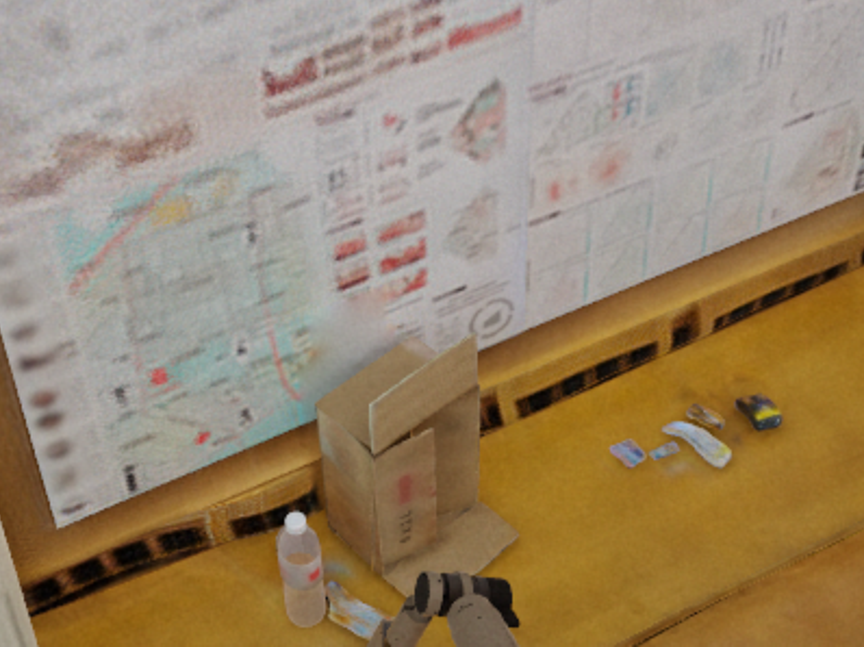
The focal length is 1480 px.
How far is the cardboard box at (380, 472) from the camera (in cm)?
236.8
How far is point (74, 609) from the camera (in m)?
2.363
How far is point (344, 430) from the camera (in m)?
2.215
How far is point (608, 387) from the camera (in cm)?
265.0
